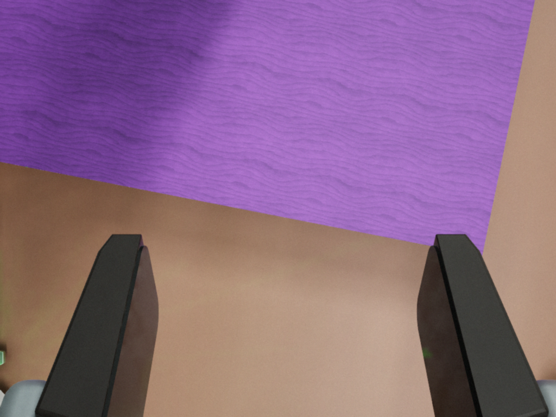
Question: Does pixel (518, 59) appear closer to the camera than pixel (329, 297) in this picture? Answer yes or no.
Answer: yes

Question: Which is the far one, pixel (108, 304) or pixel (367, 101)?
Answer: pixel (367, 101)

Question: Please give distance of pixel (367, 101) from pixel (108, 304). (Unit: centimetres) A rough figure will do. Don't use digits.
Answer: forty-seven centimetres

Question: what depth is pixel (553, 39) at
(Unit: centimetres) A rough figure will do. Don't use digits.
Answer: sixty-two centimetres

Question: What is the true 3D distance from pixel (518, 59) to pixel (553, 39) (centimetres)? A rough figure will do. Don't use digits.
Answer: ten centimetres

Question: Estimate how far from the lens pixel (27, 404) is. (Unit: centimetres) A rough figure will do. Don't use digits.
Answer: nine centimetres

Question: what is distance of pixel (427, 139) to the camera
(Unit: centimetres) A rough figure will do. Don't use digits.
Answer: fifty-five centimetres

